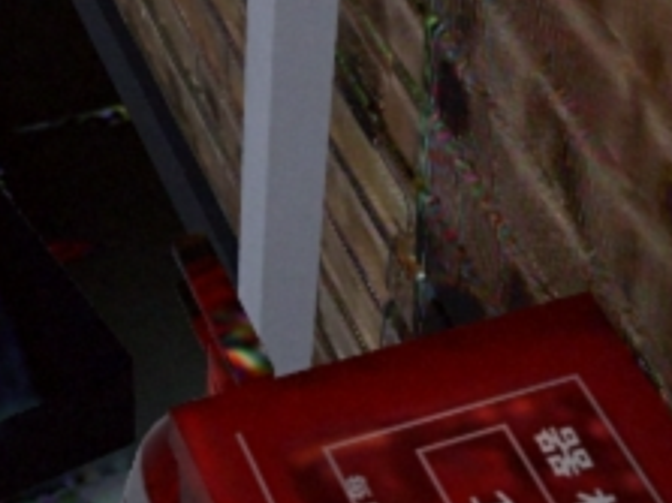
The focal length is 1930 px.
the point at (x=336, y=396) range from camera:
0.84m
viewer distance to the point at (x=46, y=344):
1.41m
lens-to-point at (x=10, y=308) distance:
1.43m
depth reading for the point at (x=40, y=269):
1.46m
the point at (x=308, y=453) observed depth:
0.82m
